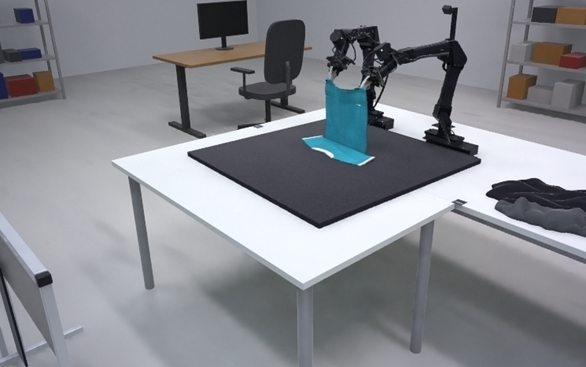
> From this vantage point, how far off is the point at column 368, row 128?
2.82m.
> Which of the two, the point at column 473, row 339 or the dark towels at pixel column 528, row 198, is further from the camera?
The point at column 473, row 339.
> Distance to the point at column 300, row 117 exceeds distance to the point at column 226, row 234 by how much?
1.32m.
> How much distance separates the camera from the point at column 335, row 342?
2.34m.
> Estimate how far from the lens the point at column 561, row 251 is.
1.78m.
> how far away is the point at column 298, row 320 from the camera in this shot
1.68m.
